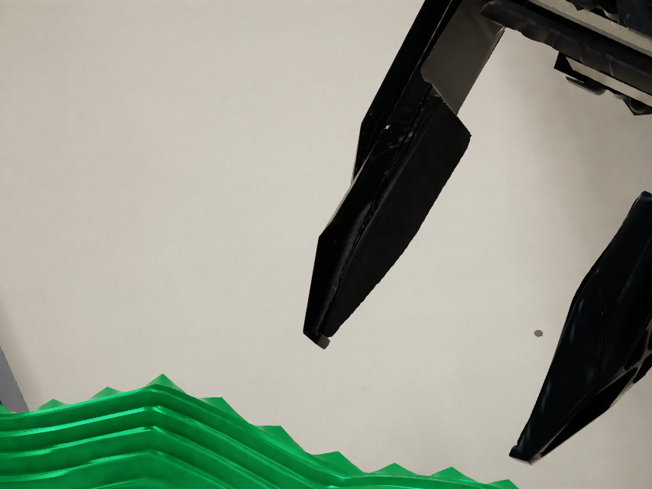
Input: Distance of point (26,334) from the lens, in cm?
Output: 46.9
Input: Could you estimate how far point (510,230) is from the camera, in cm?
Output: 49.5
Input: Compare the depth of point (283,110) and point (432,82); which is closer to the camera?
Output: point (432,82)
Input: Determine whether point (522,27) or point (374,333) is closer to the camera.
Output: point (522,27)
